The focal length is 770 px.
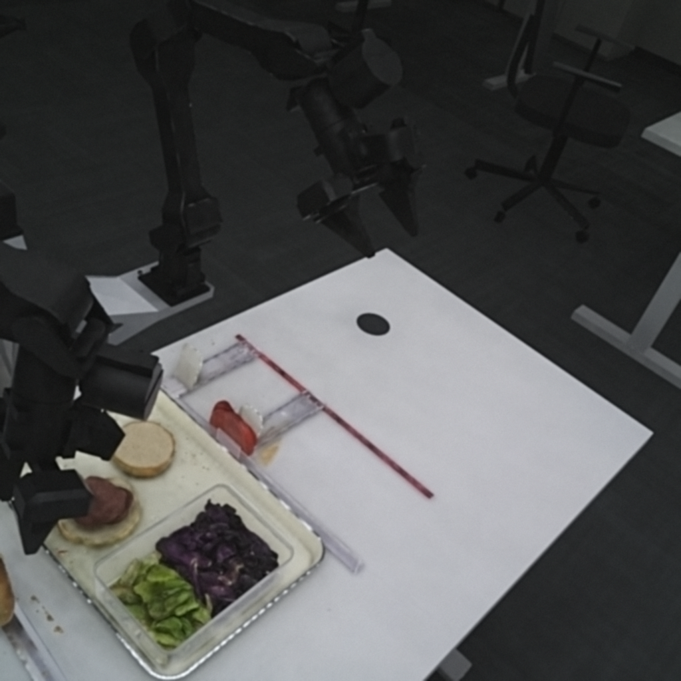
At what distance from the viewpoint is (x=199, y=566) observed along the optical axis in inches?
34.45

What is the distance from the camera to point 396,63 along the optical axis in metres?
0.85

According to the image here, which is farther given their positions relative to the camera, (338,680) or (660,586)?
(660,586)

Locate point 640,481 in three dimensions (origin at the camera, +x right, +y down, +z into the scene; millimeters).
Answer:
(881, 415, 2256)

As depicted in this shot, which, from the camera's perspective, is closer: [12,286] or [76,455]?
[12,286]

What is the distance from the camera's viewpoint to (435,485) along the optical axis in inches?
42.24

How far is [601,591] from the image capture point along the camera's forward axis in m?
1.93

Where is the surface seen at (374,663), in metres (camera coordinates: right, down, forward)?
(0.037, 0.360, 0.855)

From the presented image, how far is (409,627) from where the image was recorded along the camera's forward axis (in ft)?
2.95

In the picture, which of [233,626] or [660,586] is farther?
[660,586]

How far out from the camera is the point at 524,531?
1045 mm

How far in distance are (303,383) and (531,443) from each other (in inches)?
14.25

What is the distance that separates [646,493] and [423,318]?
123.3 centimetres

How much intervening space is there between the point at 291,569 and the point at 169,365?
37.8cm

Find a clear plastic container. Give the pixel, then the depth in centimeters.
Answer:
(257, 518), 90.8 centimeters

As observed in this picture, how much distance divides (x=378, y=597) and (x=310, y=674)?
5.11 inches

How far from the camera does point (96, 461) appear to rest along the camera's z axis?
97.8 cm

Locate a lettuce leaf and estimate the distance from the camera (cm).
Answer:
(162, 583), 82.2 cm

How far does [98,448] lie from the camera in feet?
2.51

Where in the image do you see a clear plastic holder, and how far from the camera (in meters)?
(236, 354), 1.180 meters
